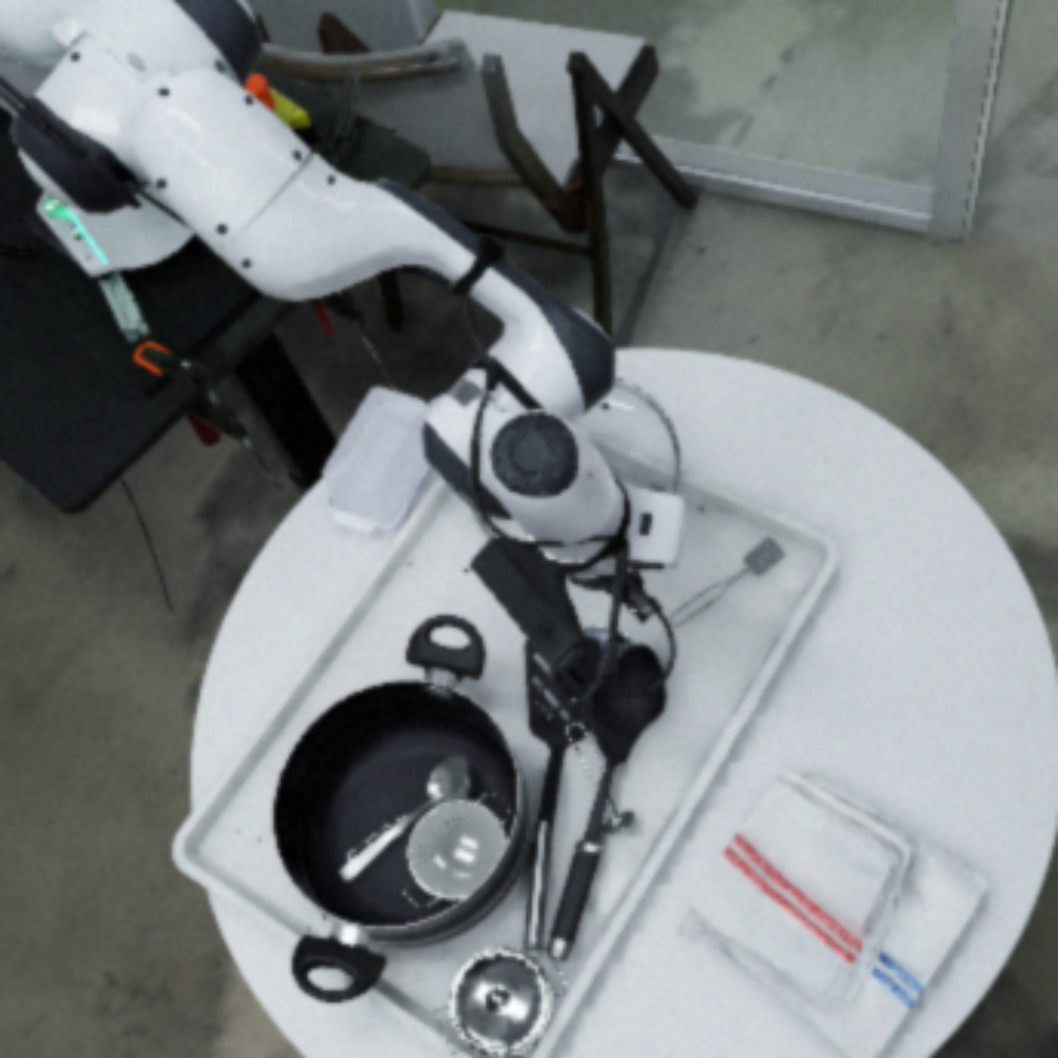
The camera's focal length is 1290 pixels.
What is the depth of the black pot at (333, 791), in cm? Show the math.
True span ≈ 25.6 cm
Edge pixels: (274, 844), (522, 768)
Apparent span = sqrt((522 - 274)^2 + (844 - 768)^2) = 259 px
Distance = focal length * true span / apparent span = 1290 * 25.6 / 259 = 127.5 cm
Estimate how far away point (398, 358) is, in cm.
254.3
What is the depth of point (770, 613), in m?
1.363
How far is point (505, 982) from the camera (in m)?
1.188
